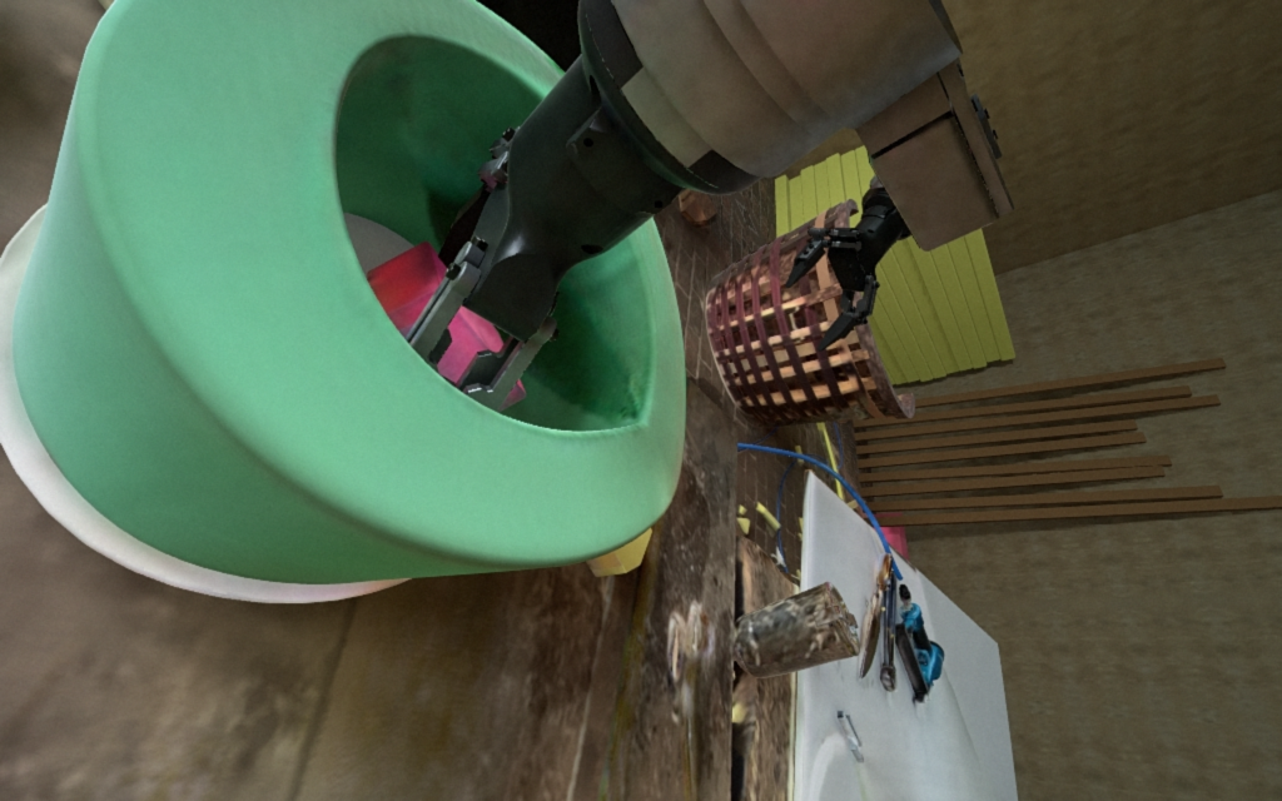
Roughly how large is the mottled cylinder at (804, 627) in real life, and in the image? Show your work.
Real span ≈ 14.2 cm
Opposite edges: (733, 646), (853, 615)
Span in pixels = sqrt((853 - 733)^2 + (646 - 615)^2) = 124 px
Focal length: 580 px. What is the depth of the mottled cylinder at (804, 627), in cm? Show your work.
Depth = focal length * real span / span in pixels = 580 * 14.2 / 124 = 66.4 cm
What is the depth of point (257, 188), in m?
0.136
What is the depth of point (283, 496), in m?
0.133
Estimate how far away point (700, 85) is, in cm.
13.0
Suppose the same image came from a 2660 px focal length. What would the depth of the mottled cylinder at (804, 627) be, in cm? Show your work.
Depth = focal length * real span / span in pixels = 2660 * 14.2 / 124 = 304.6 cm
